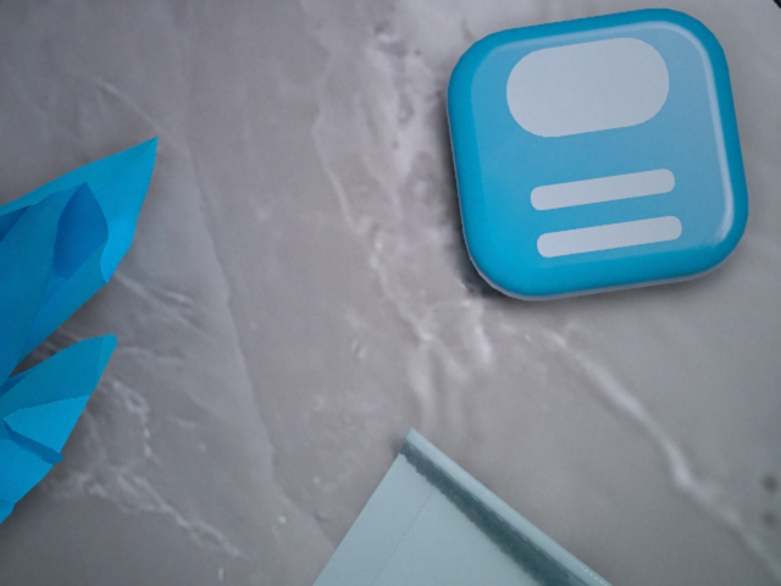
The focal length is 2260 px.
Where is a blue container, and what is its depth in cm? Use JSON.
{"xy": [582, 188], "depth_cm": 47.1}
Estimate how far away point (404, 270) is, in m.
0.49
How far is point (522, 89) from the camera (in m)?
0.47
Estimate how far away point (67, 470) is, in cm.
48.7
